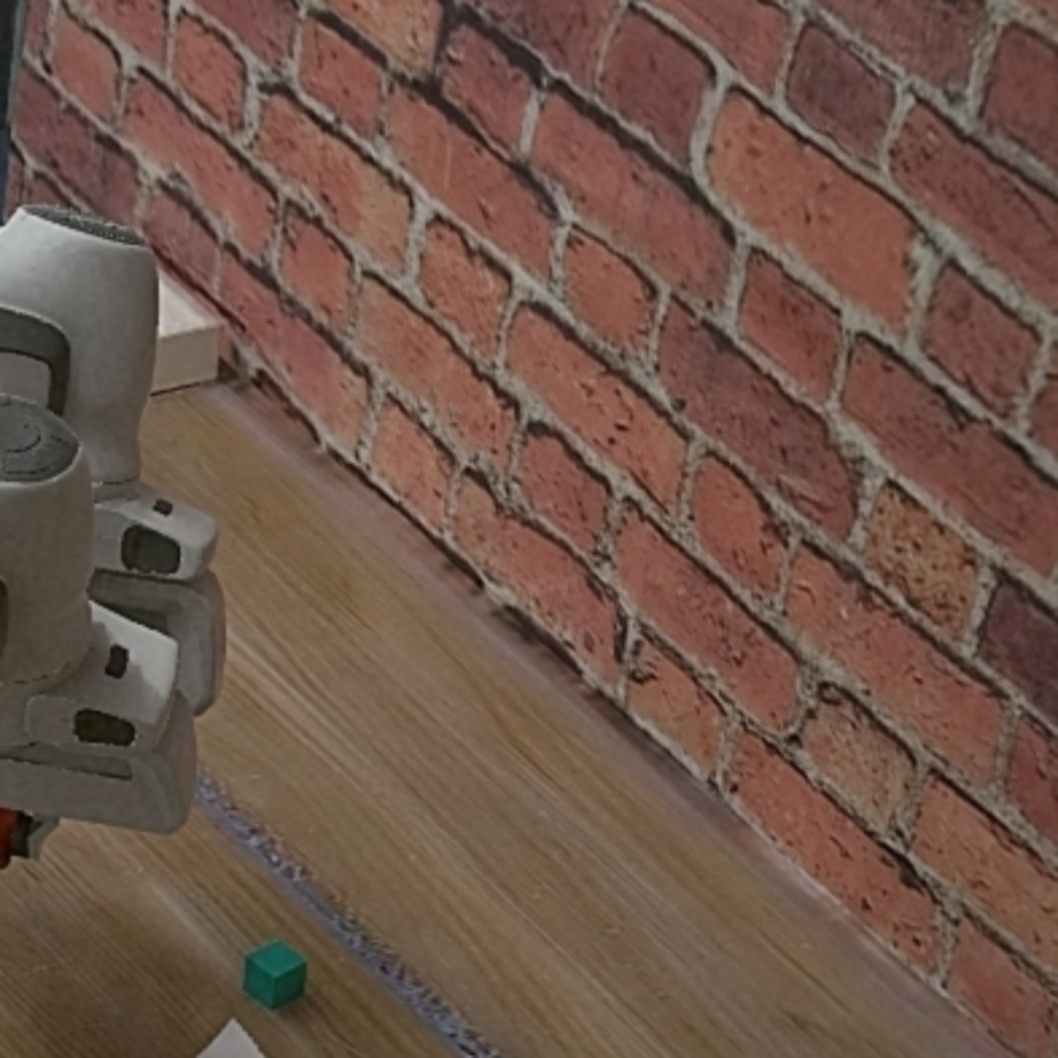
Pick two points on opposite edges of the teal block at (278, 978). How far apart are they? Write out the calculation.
True size ≈ 3.9 cm
Edges: (247, 955), (302, 995)
Apparent size = √((302 − 247)² + (995 − 955)²) = 68 px
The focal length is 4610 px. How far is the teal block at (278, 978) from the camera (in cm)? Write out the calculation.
Distance = focal length × true size ÷ apparent size = 4610 × 3.9 ÷ 68 = 264.4 cm
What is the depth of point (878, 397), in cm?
253.3
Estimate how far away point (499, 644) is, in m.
2.875
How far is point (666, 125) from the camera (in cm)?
264.9
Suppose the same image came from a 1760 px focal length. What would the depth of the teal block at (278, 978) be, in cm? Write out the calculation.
Distance = focal length × true size ÷ apparent size = 1760 × 3.9 ÷ 68 = 100.9 cm
